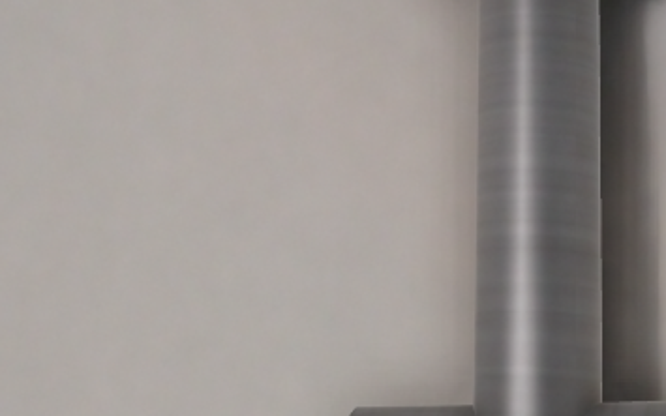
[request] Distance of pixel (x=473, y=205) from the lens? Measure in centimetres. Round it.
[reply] 11 centimetres
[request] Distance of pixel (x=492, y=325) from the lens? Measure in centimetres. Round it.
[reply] 10 centimetres
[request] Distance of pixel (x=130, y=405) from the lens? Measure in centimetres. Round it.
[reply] 12 centimetres
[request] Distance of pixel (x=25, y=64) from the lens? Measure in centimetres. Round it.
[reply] 13 centimetres
